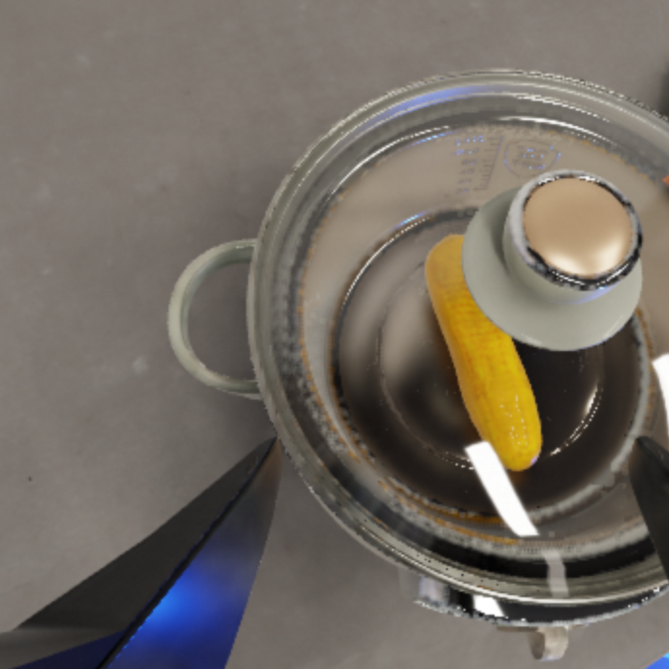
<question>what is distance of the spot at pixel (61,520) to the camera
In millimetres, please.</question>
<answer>337 millimetres.</answer>
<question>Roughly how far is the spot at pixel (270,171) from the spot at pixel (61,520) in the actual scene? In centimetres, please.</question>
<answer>25.9 centimetres.</answer>
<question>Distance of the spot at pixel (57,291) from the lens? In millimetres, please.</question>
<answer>384 millimetres.</answer>
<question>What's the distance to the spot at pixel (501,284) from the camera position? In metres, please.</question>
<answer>0.182 metres.</answer>
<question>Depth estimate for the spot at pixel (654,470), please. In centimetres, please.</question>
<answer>10.6 centimetres.</answer>
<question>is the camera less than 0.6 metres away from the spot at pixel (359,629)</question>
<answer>Yes.</answer>
